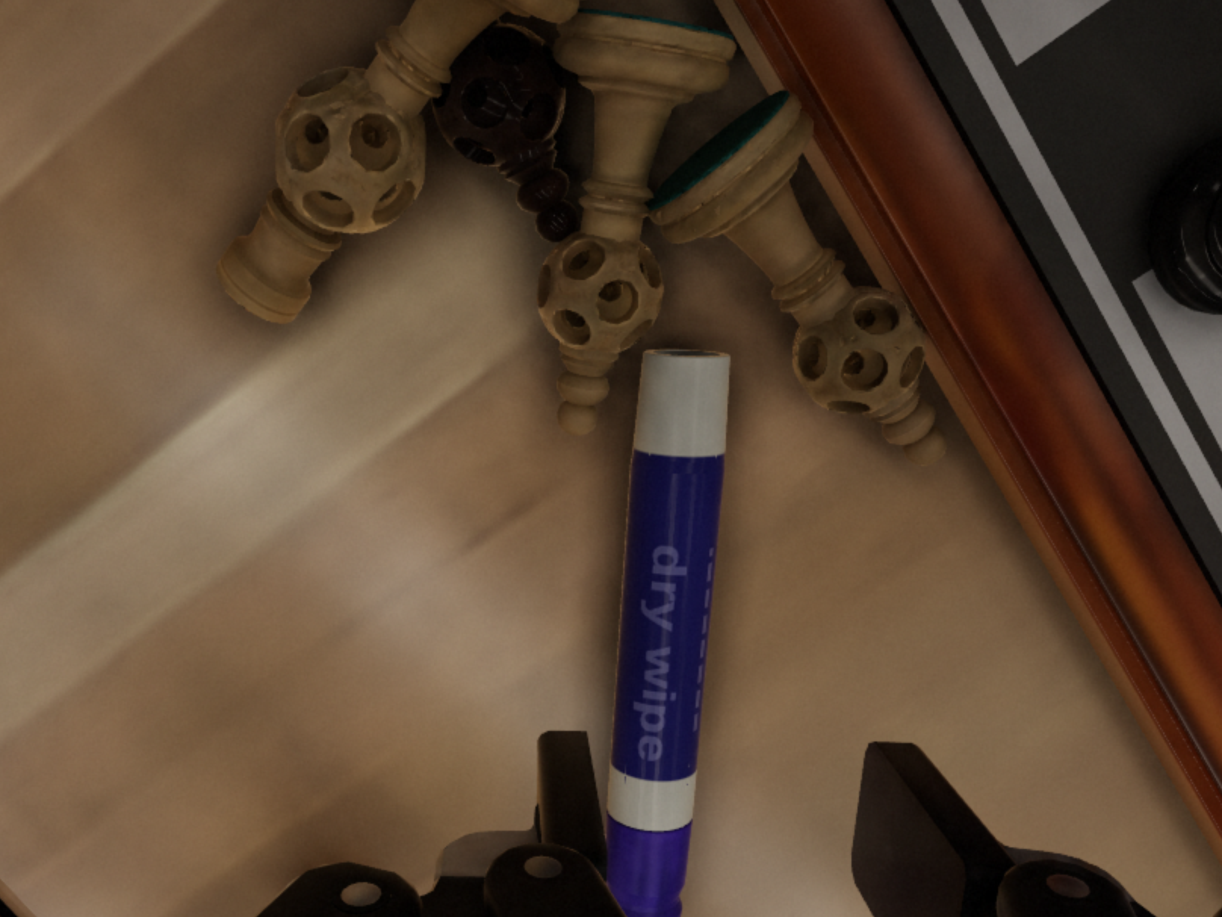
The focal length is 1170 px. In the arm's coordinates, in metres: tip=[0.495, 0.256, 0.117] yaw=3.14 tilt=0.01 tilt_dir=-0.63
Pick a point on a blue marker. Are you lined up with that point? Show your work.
Blue marker: at (660, 516)
Where the gripper would land: (674, 665)
Offset right in the picture ≈ -0.004 m
Offset up in the picture ≈ 0.027 m
Picture right, in the arm's axes = (cos(yaw), sin(yaw)) = (cos(3.14), sin(3.14)) = (-1.000, 0.002)
Picture up, in the arm's axes = (-sin(yaw), cos(yaw)) = (-0.002, -1.000)
Move = offset right × picture right + offset up × picture up = -0.004 × (-1.000, 0.002) + 0.027 × (-0.002, -1.000) = (0.004, -0.027) m
New position = tip + move = (0.495, 0.256) + (0.004, -0.027) = (0.499, 0.229) m
Length of the move = √(0.004² + (-0.027)²) = 0.027 m
Lined up (within 0.02 m)? 0.027 ≥ 0.02, so no
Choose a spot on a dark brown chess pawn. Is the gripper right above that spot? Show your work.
Dark brown chess pawn: at (516, 115)
Where the gripper would land: (674, 665)
Offset right in the picture ≈ -0.031 m
Offset up in the picture ≈ 0.093 m
Picture right, in the arm's axes = (cos(yaw), sin(yaw)) = (cos(3.14), sin(3.14)) = (-1.000, 0.002)
Picture up, in the arm's axes = (-sin(yaw), cos(yaw)) = (-0.002, -1.000)
Move = offset right × picture right + offset up × picture up = -0.031 × (-1.000, 0.002) + 0.093 × (-0.002, -1.000) = (0.031, -0.093) m
New position = tip + move = (0.495, 0.256) + (0.031, -0.093) = (0.526, 0.163) m
Length of the move = √(0.031² + (-0.093)²) = 0.098 m
Lined up (within 0.02 m)? 0.098 ≥ 0.02, so no
